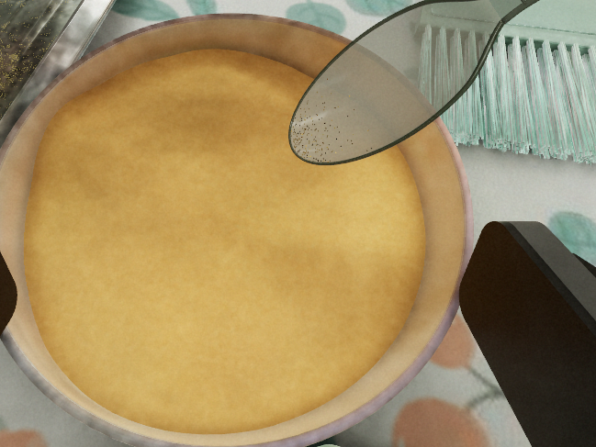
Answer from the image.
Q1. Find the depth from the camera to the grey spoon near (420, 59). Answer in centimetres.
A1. 9 centimetres

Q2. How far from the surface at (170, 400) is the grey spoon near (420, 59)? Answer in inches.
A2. 4 inches

